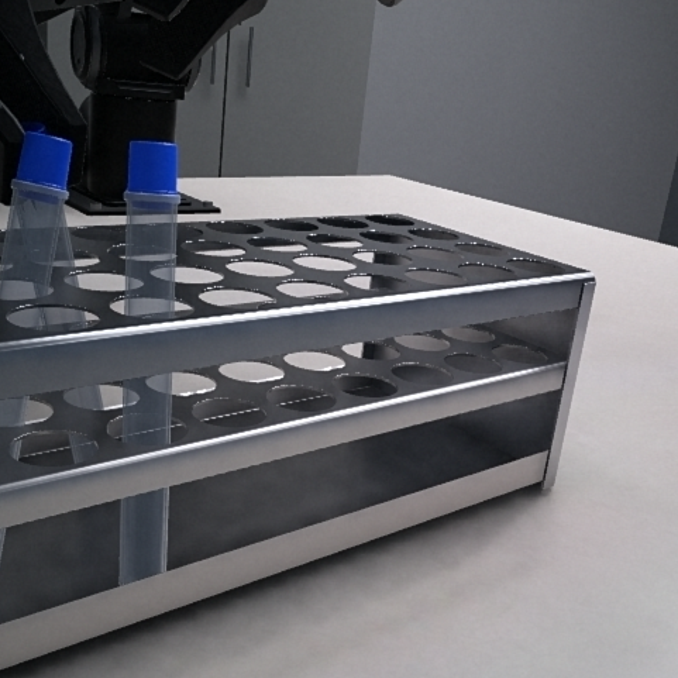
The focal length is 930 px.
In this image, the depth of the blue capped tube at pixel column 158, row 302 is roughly twenty-four centimetres.
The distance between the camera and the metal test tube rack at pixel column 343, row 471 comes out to thirty-five centimetres.
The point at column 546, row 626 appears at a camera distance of twenty-seven centimetres.
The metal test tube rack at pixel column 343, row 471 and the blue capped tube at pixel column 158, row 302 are thirteen centimetres apart.
